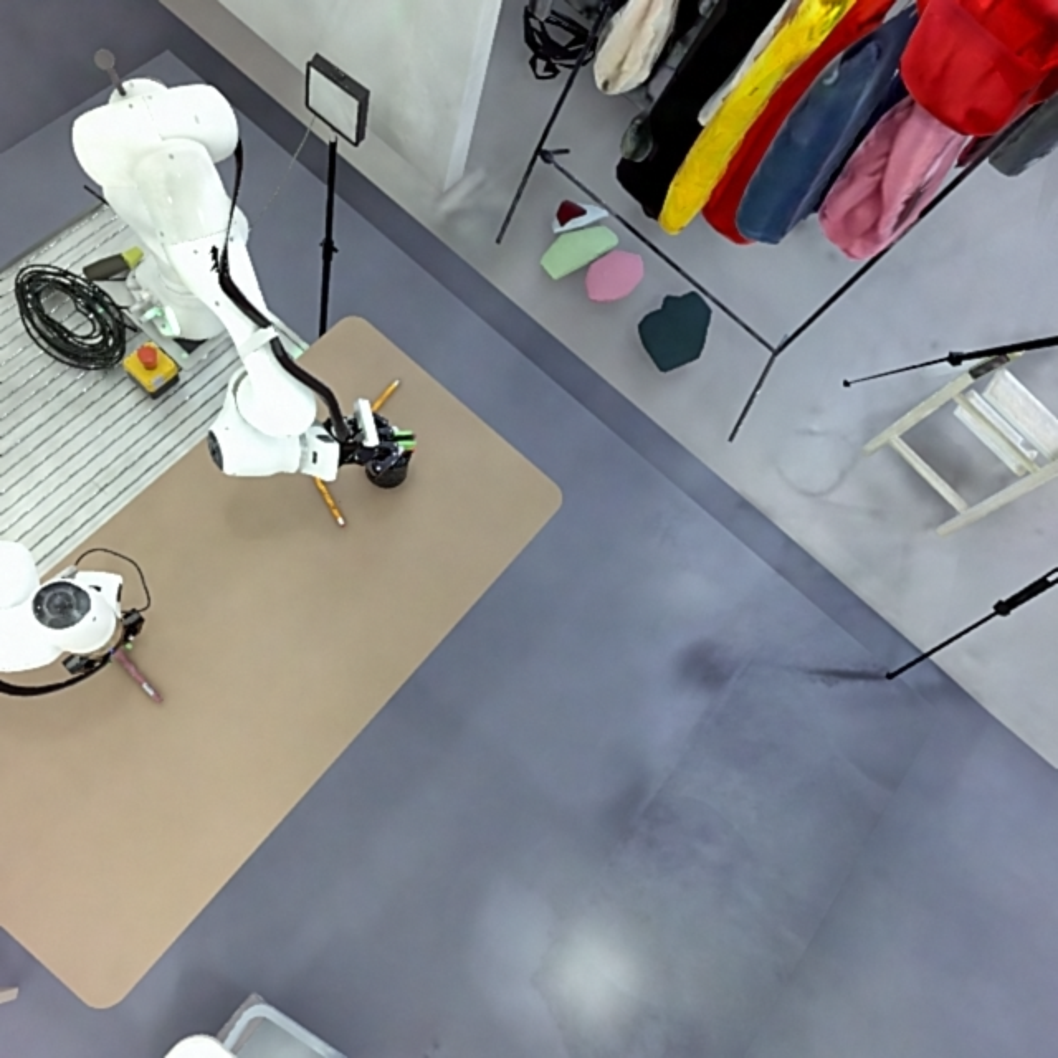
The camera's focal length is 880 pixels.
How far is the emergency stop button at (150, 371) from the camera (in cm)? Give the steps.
Physical size ~ 8.4 cm
Edge pixels: (137, 385), (166, 356)
Size in pixels = sqrt((166 - 137)**2 + (385 - 356)**2) = 41 px
Distance from the camera = focal length * physical size / size in pixels = 880 * 8.4 / 41 = 180.3 cm
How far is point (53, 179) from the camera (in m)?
2.761
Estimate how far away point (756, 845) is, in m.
2.594
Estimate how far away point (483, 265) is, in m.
3.012
